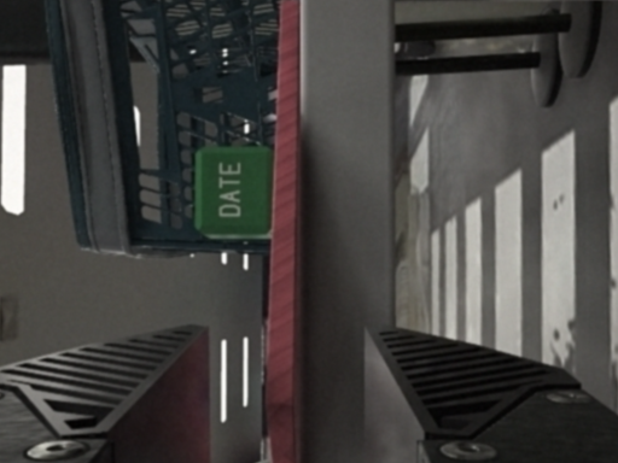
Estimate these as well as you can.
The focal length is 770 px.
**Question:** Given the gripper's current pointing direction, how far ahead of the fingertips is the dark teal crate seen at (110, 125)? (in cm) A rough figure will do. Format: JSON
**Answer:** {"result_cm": 36}

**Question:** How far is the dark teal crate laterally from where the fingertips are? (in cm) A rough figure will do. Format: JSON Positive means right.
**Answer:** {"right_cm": -13}

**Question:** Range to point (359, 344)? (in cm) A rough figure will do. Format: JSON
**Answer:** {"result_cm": 17}

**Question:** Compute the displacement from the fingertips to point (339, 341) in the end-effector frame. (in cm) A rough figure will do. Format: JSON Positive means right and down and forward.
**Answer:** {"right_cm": 1, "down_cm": 0, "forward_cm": 3}

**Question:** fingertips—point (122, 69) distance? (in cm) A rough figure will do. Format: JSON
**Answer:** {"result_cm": 41}

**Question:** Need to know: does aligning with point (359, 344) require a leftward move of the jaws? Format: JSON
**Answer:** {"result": false}

